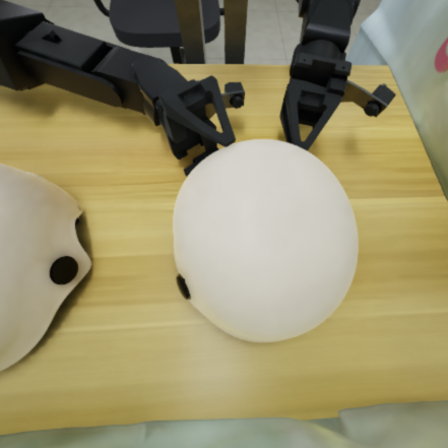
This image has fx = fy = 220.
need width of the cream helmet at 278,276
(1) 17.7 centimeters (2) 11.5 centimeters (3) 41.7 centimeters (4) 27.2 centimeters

1

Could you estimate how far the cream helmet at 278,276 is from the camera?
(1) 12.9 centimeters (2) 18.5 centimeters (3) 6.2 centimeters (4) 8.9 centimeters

2

